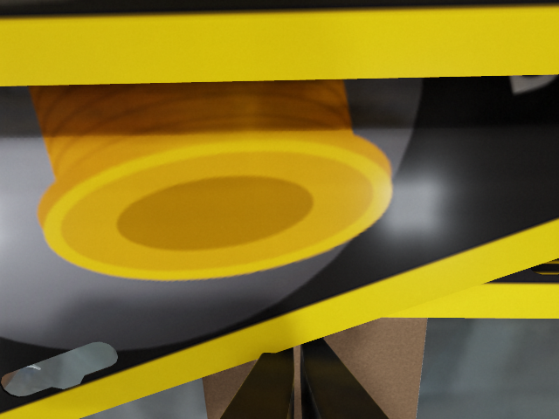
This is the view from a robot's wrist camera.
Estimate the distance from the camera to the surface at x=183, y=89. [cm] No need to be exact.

~6 cm.

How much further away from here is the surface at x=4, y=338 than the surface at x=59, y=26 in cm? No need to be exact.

~3 cm.

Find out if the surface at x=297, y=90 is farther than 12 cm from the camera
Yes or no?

No.

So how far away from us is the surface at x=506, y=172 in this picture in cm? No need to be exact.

~7 cm.

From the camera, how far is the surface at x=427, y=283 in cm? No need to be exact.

~7 cm.

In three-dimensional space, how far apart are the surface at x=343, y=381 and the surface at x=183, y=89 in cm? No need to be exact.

~5 cm.

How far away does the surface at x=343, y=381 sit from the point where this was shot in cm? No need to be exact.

~7 cm.

